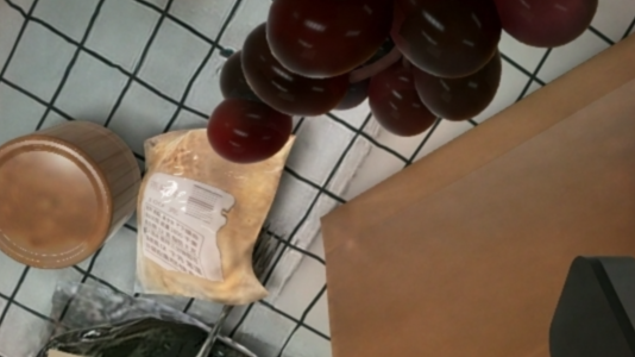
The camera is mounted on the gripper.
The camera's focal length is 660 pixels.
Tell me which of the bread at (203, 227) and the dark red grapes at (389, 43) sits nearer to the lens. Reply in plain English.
The nearer one is the dark red grapes.
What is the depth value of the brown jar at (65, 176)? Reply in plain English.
Somewhere near 394 mm.
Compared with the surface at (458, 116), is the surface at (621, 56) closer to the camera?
no
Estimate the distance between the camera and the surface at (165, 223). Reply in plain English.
It's about 409 mm away.
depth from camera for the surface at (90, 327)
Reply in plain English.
Estimated at 474 mm.
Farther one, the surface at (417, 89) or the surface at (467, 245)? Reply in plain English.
The surface at (467, 245), it's more distant.
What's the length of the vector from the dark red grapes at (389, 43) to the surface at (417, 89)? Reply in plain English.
Around 13 mm.
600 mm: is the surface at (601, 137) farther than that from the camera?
no
